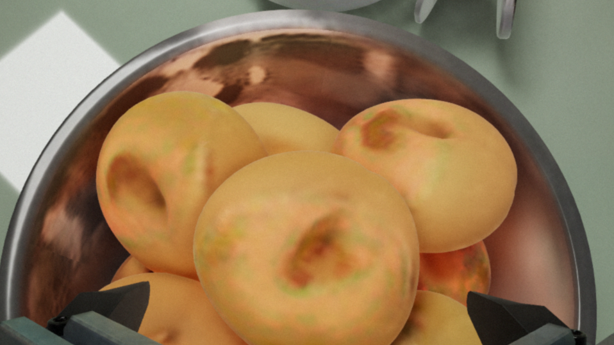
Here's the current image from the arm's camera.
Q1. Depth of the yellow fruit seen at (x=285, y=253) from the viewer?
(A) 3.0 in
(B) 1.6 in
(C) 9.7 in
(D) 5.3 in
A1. (C) 9.7 in

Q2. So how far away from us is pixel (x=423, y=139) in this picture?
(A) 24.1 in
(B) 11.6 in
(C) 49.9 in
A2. (B) 11.6 in

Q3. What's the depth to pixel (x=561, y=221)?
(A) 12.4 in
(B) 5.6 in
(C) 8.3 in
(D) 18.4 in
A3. (A) 12.4 in

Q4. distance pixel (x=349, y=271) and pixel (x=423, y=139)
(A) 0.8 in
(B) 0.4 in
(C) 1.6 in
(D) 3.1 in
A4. (D) 3.1 in

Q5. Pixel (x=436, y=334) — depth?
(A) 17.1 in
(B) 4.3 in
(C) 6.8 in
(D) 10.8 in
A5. (D) 10.8 in

